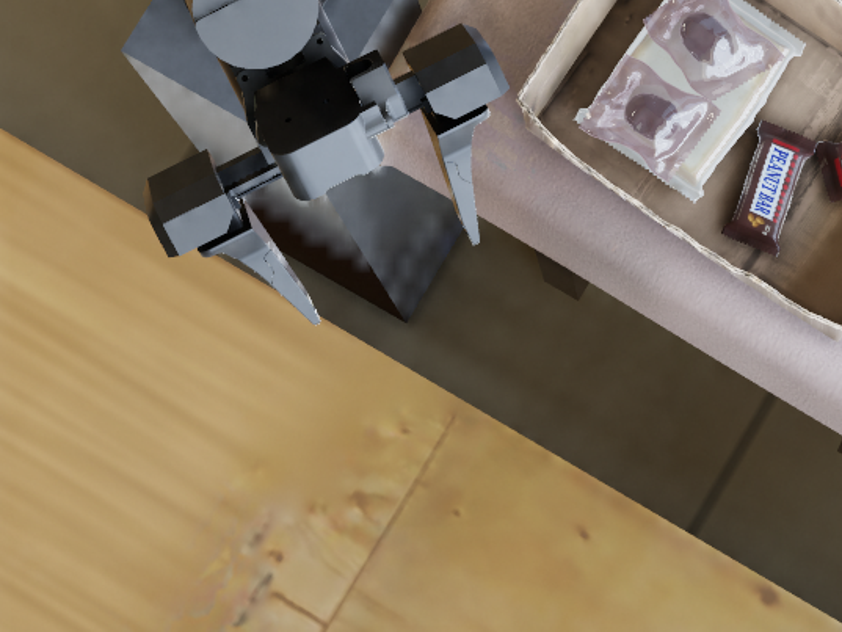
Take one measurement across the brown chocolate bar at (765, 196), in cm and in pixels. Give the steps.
Real size ≈ 8.0 cm
Edge pixels: (748, 246), (789, 130)
Size in the image = √((789 − 748)² + (246 − 130)²) = 123 px
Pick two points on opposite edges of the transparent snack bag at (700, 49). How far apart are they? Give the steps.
Real size ≈ 5.0 cm
Edge pixels: (679, 67), (740, 17)
Size in the image = √((740 − 679)² + (67 − 17)²) = 79 px
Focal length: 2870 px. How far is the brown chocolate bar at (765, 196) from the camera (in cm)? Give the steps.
Depth = focal length × real size ÷ size in the image = 2870 × 8.0 ÷ 123 = 186.7 cm
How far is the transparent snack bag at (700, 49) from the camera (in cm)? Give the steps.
Depth = focal length × real size ÷ size in the image = 2870 × 5.0 ÷ 79 = 181.6 cm
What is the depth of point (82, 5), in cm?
265.0
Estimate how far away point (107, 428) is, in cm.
211.4
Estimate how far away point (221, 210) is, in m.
1.40
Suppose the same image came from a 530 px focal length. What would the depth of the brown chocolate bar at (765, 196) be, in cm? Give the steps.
Depth = focal length × real size ÷ size in the image = 530 × 8.0 ÷ 123 = 34.5 cm
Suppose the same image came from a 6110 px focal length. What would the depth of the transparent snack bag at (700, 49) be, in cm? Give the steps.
Depth = focal length × real size ÷ size in the image = 6110 × 5.0 ÷ 79 = 386.7 cm
